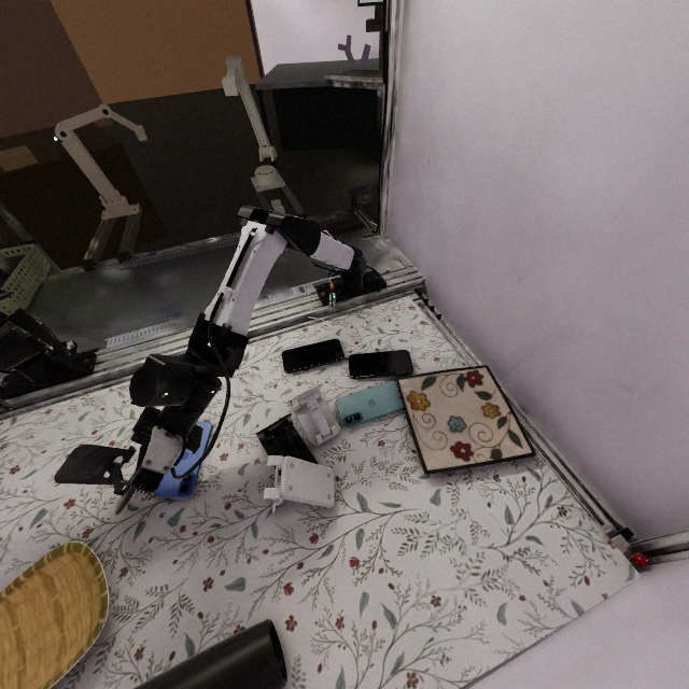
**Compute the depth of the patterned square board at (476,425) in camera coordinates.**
The depth of the patterned square board at (476,425) is 24.6 inches.

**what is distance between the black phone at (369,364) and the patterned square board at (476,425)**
The patterned square board at (476,425) lies at a distance from the black phone at (369,364) of about 10.2 inches.

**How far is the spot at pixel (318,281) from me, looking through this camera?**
Seen from the camera, the spot at pixel (318,281) lies at a depth of 37.5 inches.

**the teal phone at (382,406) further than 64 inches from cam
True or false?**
false

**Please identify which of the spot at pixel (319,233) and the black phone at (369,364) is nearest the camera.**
When the spot at pixel (319,233) and the black phone at (369,364) are compared by distance to the camera, the closer is the spot at pixel (319,233).

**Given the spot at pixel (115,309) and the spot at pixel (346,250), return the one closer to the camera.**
Comparing the spot at pixel (115,309) and the spot at pixel (346,250), the smaller distance from the camera belongs to the spot at pixel (346,250).

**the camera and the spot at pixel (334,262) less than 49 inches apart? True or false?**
true

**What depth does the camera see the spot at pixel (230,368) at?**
The distance from the camera to the spot at pixel (230,368) is 19.8 inches.

